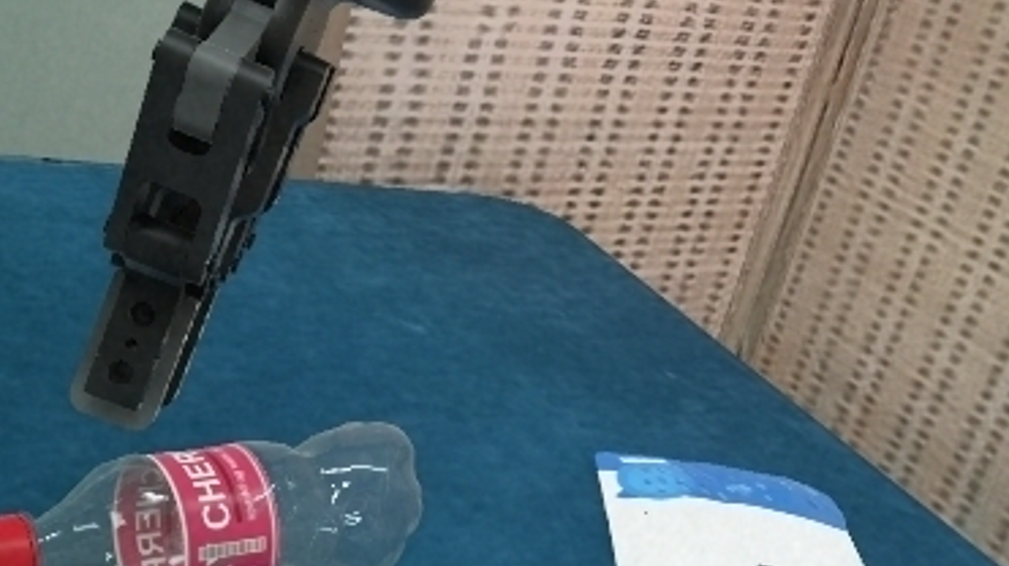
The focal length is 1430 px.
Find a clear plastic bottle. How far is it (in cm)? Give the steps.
Location: (248, 515)
Edge pixels: (38, 555), (420, 499)
Span in pixels = sqrt((420 - 38)^2 + (555 - 499)^2) = 386 px
True span ≈ 14.1 cm
Depth = focal length * true span / span in pixels = 1430 * 14.1 / 386 = 52.2 cm
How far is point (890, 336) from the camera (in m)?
1.113
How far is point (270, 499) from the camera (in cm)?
50.9
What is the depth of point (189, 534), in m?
0.486
